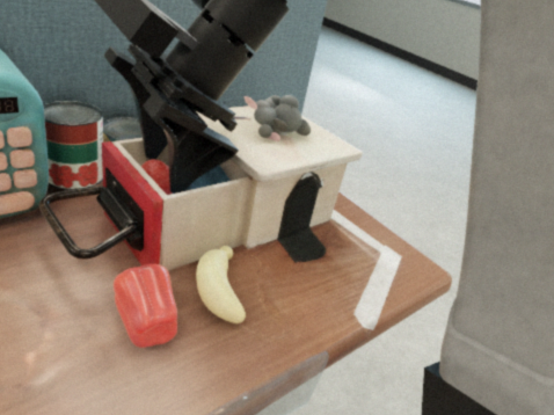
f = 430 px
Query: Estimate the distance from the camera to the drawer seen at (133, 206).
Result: The camera is 0.403 m from the drawer seen at (133, 206).
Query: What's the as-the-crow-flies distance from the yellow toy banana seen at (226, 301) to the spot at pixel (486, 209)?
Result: Around 0.263 m.
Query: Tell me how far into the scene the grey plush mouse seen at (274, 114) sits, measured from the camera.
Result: About 0.474 m from the camera.
